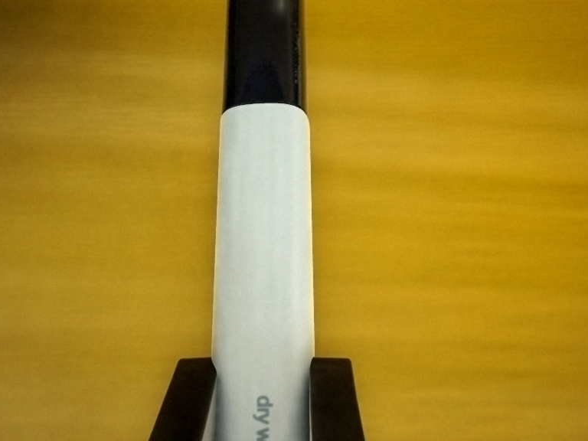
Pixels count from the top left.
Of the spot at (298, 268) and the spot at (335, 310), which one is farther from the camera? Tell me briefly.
Farther: the spot at (335, 310)
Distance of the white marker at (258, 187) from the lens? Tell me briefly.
I'd estimate 3.6in.
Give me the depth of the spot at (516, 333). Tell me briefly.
Approximately 5.3in.
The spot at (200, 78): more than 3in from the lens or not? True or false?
true
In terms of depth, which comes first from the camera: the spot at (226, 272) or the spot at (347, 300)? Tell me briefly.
That's the spot at (226, 272).
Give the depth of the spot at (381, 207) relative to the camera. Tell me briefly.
Somewhere near 5.7in.
